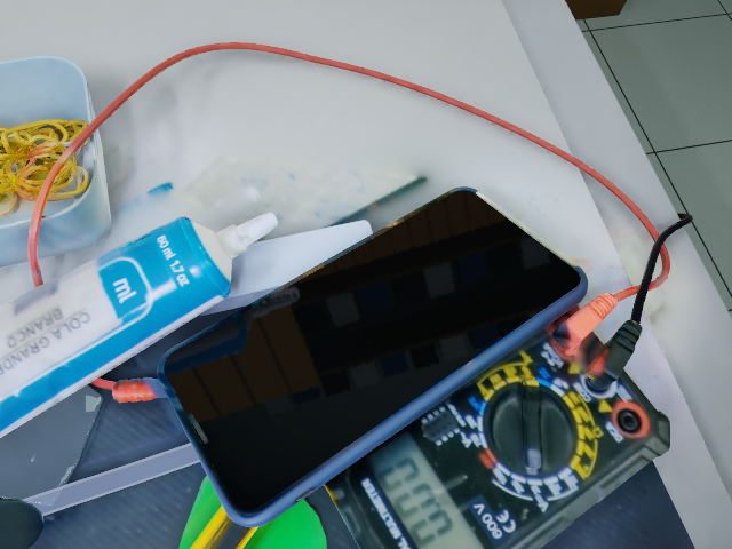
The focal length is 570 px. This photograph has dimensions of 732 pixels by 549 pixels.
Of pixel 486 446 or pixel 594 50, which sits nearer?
pixel 486 446

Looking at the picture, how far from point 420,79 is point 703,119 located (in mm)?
1305

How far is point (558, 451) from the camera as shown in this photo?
20.4 centimetres

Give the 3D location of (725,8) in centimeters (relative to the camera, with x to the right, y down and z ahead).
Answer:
(96.1, -71.1, 151.6)

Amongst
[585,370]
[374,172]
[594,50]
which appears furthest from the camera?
[594,50]

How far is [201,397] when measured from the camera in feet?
0.675

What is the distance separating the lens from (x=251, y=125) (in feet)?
0.977

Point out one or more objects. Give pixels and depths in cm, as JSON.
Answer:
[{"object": "phone", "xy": [342, 320], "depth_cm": 22.2}, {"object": "translucent strip", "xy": [118, 479], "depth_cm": 20.9}, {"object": "multimeter probe plugs", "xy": [615, 357], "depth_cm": 20.4}, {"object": "red probe cable", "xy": [38, 279], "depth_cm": 23.9}]

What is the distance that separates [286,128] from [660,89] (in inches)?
53.77

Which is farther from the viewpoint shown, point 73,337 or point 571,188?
point 571,188

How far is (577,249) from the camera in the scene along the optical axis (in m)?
0.277

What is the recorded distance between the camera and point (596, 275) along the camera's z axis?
0.891 feet

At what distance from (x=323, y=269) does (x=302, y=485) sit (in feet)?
0.300

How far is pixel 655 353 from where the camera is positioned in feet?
0.840

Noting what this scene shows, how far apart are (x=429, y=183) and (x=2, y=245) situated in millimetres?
193

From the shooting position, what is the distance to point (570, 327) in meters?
0.208

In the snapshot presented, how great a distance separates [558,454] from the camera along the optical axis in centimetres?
20.3

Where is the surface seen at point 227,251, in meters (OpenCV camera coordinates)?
(-0.054, -0.009, 0.222)
